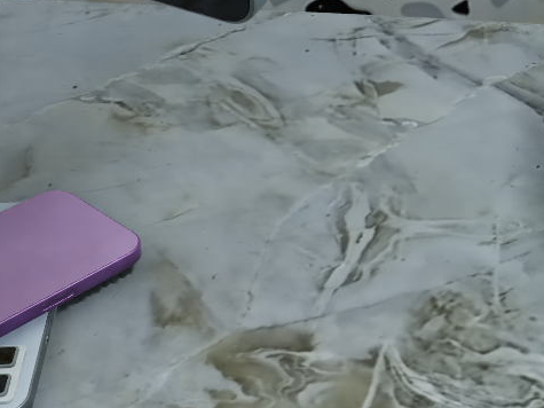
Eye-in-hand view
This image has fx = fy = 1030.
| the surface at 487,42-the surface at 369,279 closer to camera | The surface at 369,279 |
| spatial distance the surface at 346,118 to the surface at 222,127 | 2.7 inches |
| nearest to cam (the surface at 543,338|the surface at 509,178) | The surface at 543,338 |
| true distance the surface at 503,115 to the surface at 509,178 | 2.6 inches |
